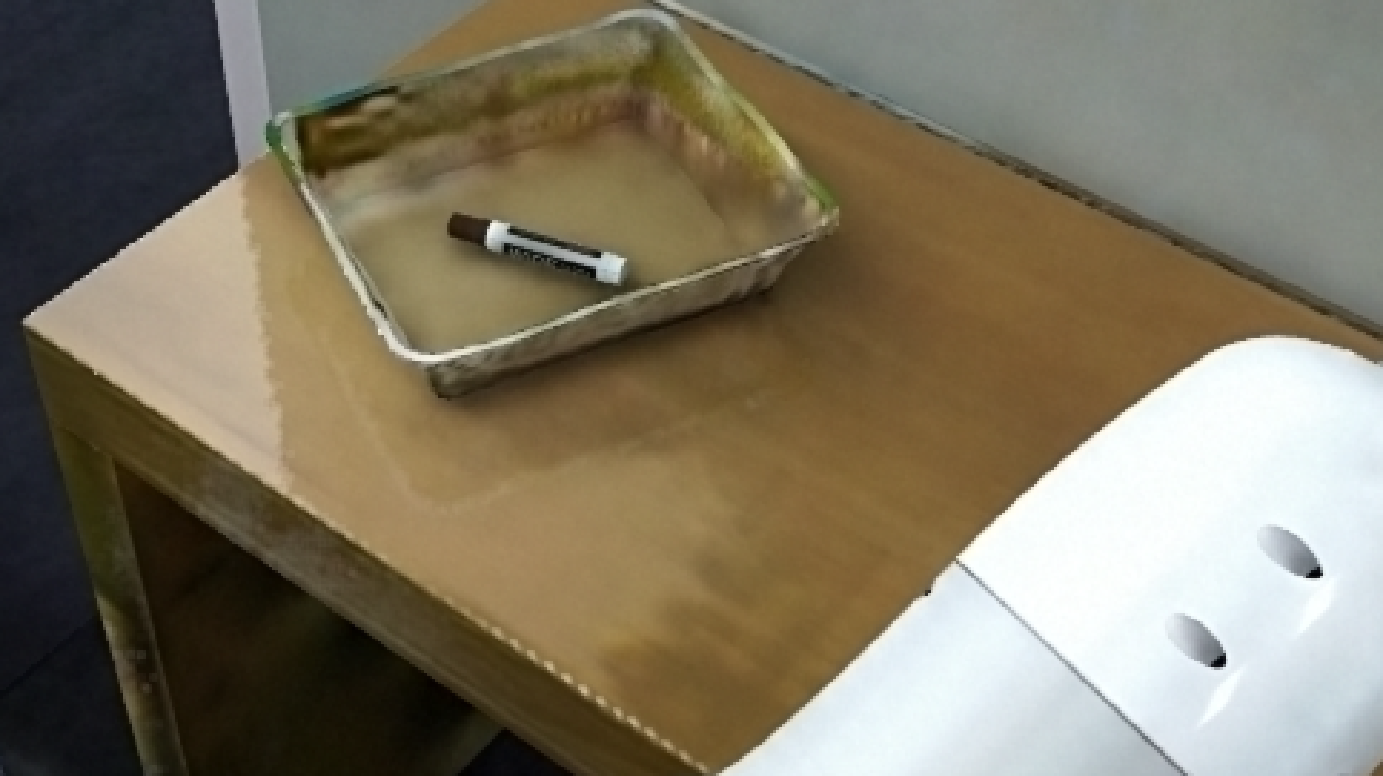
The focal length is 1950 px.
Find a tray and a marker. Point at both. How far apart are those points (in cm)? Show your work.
Tray: pixel (642, 118), depth: about 134.7 cm
Marker: pixel (534, 241), depth: about 123.9 cm
Gap in the image plane: about 12.1 cm
Depth gap = 134.7 - 123.9 = 10.8 cm
Total distance = sqrt(gap in the image plane^2 + depth gap^2) = sqrt(12.1^2 + 10.8^2) = 16.2 cm
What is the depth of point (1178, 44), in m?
1.197
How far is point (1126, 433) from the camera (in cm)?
48.1
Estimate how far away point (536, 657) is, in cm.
104.3
